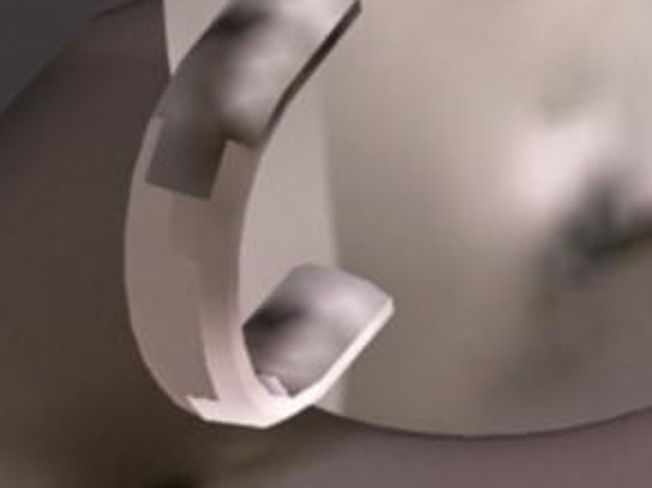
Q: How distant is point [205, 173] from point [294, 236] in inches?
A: 1.7
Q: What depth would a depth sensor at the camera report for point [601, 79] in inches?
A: 23.6
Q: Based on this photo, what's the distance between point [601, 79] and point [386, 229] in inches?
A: 1.2
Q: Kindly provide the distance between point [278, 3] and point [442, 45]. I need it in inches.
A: 0.7
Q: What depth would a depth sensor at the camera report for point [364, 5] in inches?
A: 23.3
